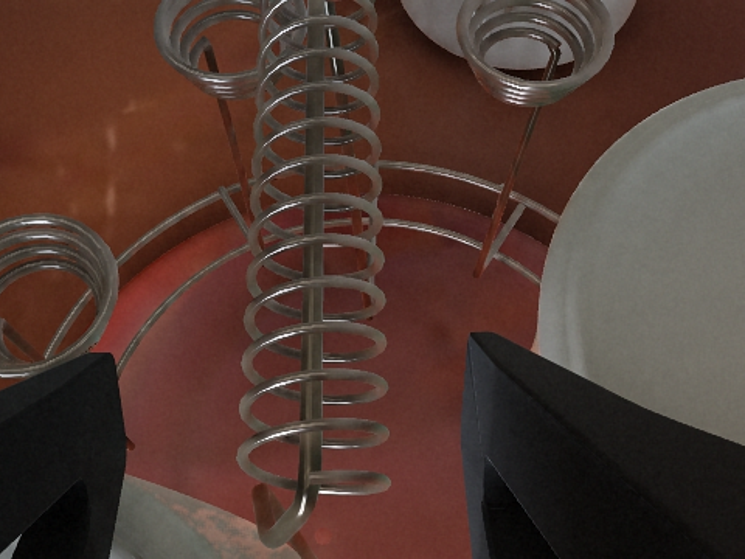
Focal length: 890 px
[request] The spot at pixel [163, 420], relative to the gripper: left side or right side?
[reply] Left.
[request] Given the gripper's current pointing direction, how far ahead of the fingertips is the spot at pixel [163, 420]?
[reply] 5 in.
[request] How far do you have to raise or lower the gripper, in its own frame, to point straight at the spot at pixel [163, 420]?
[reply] Down by 4 in.
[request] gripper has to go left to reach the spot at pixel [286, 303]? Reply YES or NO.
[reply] YES.
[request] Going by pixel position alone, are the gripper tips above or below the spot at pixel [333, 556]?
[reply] Above.
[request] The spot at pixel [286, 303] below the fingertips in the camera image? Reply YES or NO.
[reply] NO.
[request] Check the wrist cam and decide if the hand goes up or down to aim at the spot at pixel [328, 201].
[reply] Up.
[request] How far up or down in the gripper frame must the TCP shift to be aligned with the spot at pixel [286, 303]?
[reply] Down by 3 in.
